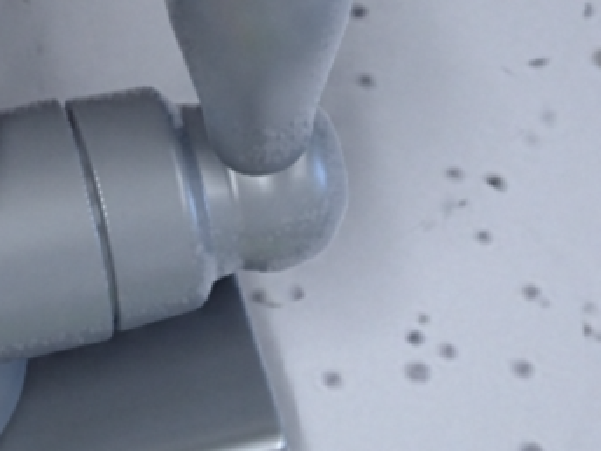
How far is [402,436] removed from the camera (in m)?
0.46

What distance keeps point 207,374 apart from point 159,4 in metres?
0.07

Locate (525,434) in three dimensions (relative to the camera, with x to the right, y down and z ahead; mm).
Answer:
(29, 27, 458)

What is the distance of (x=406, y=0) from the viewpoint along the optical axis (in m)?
0.49

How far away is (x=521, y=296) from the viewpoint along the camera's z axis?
18.46 inches

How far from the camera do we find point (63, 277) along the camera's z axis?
416 millimetres

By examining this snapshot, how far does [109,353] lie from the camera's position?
44.5 centimetres

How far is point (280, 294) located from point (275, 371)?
0.01 metres

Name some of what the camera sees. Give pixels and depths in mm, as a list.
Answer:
- tap lever [275, 16]: 387 mm

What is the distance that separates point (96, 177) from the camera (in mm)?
417

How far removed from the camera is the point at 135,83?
487mm

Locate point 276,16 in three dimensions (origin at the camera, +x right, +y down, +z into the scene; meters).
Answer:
(-0.003, -0.023, 0.387)

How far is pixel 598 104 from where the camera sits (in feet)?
1.59
